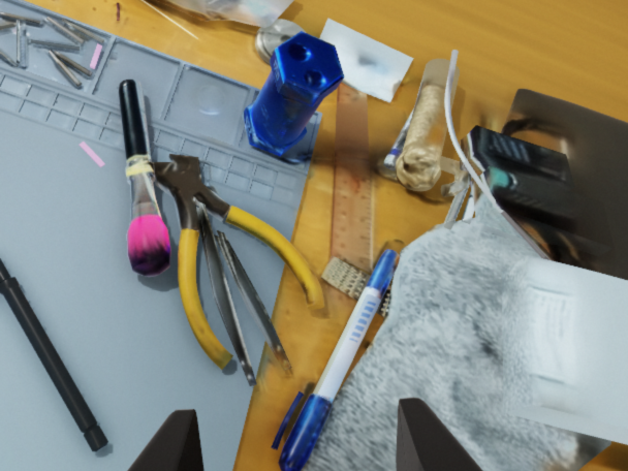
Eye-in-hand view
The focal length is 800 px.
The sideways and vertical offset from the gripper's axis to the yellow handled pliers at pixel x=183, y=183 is 6.2 centimeters left and 13.7 centimeters down.
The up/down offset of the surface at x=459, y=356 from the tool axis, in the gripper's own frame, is 23.1 centimeters down.
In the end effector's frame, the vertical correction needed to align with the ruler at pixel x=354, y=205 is 16.9 centimeters down.
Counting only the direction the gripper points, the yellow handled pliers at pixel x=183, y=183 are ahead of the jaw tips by 32.8 centimeters.
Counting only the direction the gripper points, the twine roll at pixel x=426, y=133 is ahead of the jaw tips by 38.3 centimeters.
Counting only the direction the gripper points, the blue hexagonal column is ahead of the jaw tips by 32.8 centimeters.
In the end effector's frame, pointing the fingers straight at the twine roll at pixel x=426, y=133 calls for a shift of 8.8 centimeters right and 13.5 centimeters down.
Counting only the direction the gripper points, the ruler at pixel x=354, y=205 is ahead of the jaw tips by 35.3 centimeters.
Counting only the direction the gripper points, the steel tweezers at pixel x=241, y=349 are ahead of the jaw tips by 26.2 centimeters.
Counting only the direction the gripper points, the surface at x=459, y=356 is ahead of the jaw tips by 27.9 centimeters.
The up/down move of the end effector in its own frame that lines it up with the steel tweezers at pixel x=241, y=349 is 20.5 centimeters down.
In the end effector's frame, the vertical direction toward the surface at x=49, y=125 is down.
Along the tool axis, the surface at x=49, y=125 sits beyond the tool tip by 34.2 centimeters.
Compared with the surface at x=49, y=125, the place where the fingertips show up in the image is lower.
